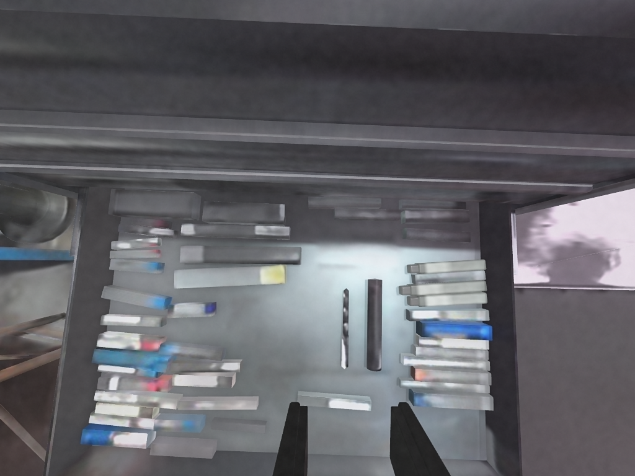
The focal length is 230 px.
<question>At what distance from the camera does point (229, 10) appear?</question>
<answer>71 millimeters</answer>
<question>Is it more than 200 millimeters from the camera to point (266, 248)? Write 1 for yes and 0 for no.</question>
<answer>1</answer>
<question>Not the pixel distance, the real one: how far is point (246, 102) from point (229, 10)?</question>
<answer>52 millimeters</answer>
<question>Give me the range from the camera to point (431, 430).</question>
<answer>327 millimeters</answer>
<question>Okay, point (213, 266) versus point (141, 78): which one's closer to the camera?</question>
<answer>point (141, 78)</answer>
<question>I wonder if point (183, 162) is further away from the camera than point (246, 102). Write 1 for yes and 0 for no.</question>
<answer>1</answer>
<question>Roughly how far is point (183, 162) from point (266, 248) in the actual scene?</question>
<answer>155 millimeters</answer>
<question>Let me check the distance from point (141, 78) to point (431, 430).</question>
<answer>479 millimeters</answer>
